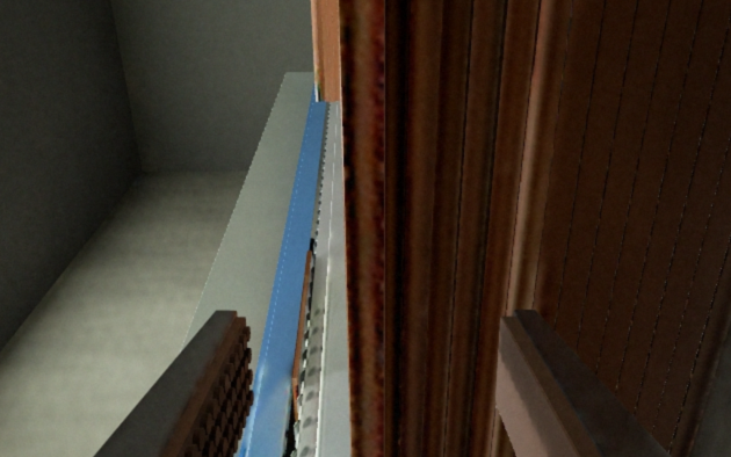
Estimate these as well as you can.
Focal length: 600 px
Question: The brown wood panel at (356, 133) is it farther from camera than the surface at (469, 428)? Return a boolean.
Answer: false

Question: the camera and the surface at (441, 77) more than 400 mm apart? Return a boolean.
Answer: false

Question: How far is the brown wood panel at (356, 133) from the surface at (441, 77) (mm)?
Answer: 64 mm

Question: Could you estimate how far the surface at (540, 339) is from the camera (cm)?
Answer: 11.0 cm

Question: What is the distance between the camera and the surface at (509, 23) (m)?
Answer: 0.168 m

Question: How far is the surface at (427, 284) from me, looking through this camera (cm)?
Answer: 20.3 cm

